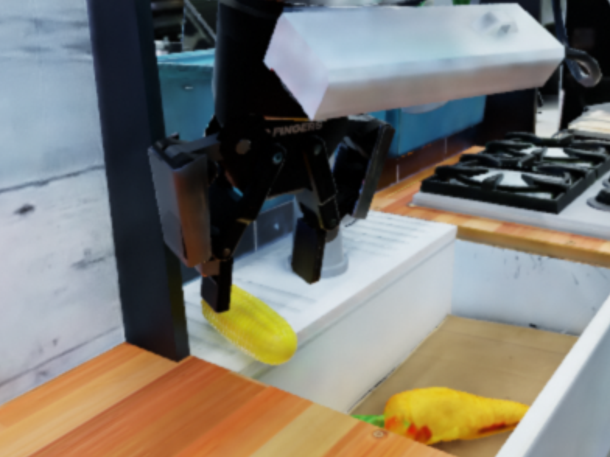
How far back from the lens is the yellow corn toy at (269, 345)? A rough figure will do. Answer: approximately 40 cm
How far off is the stove knob at (604, 196) from whoever took this picture? A rough figure will do. Answer: approximately 66 cm
Less than 25 cm from the camera: is that where the spot at pixel (134, 443) is? Answer: no
need distance the spot at pixel (134, 443) to the yellow corn toy at (269, 345)
A rough figure will do. Answer: approximately 10 cm
I'd like the distance from the camera to the spot at pixel (410, 258). A rough figure will do. Answer: approximately 59 cm
